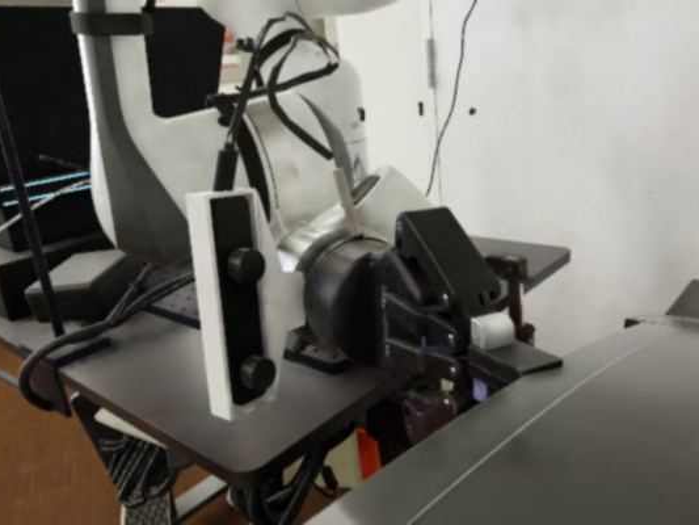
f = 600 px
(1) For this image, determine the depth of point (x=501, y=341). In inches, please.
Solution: Approx. 10.2 inches.
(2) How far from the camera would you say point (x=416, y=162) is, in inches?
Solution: Approx. 69.4 inches.
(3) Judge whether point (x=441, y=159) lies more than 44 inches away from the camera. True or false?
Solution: True.
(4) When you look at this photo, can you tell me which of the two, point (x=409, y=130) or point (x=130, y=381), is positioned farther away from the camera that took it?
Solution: Point (x=409, y=130).
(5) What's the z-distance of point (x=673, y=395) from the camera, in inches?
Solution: Approx. 8.1 inches.
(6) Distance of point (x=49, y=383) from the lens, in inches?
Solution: Approx. 26.3 inches.
